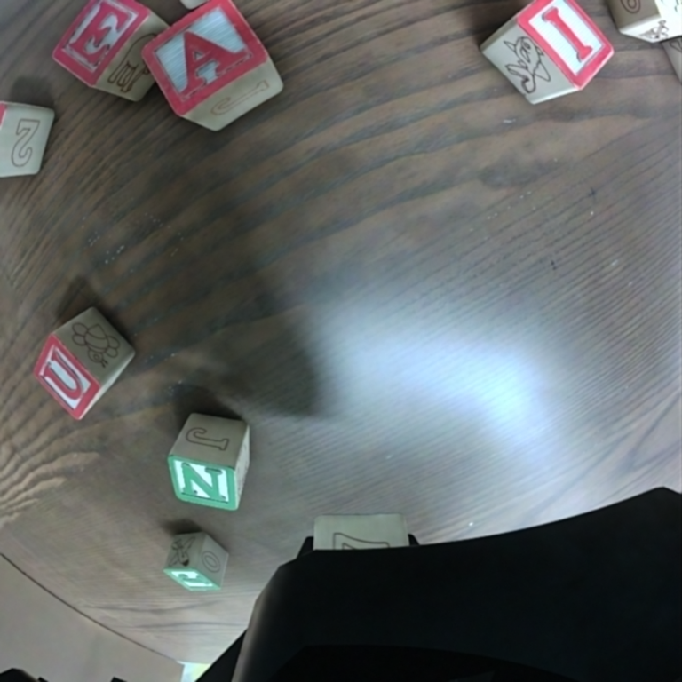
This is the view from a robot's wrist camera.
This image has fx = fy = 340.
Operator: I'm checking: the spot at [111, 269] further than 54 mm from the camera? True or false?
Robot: true
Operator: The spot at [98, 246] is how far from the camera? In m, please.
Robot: 0.115 m, roughly.
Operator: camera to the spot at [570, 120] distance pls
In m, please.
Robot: Somewhere near 0.097 m.
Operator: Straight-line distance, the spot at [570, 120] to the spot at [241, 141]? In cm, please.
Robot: About 12.9 cm, straight-line.
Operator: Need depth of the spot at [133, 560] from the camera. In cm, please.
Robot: That's 22.1 cm.
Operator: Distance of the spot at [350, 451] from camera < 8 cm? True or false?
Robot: false
